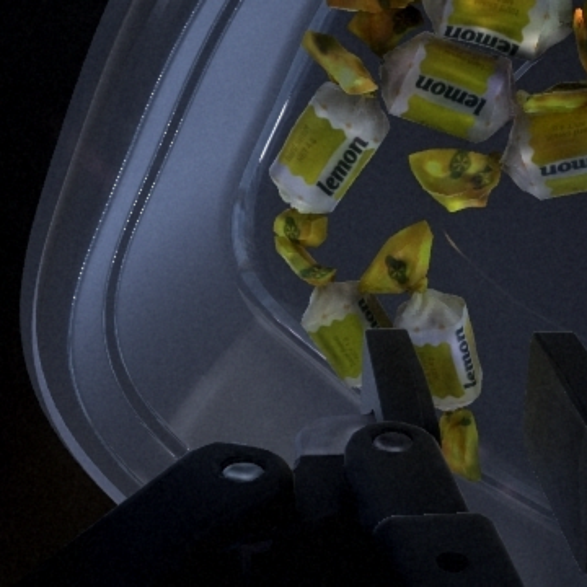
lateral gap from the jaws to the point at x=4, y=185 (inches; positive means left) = 3.7
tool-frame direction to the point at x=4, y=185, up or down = up
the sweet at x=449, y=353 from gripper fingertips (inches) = 1.4
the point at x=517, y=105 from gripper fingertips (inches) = 2.0
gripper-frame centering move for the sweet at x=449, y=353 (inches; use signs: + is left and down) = -0.1, 0.4
